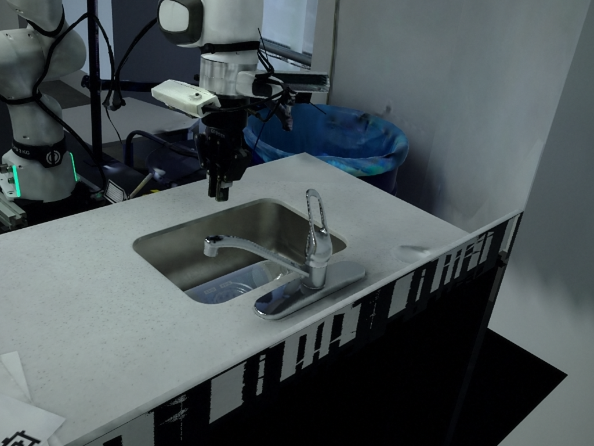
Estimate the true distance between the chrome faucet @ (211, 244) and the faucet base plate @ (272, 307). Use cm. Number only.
16.7
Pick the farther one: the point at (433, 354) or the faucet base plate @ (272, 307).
point at (433, 354)
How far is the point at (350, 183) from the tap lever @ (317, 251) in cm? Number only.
51.1
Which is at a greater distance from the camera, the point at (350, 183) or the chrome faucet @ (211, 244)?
point at (350, 183)
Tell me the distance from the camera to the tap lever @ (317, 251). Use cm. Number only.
101.1
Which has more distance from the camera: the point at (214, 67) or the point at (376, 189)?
point at (376, 189)
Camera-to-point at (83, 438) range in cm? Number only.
62.1
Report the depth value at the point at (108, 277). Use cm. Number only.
104.4
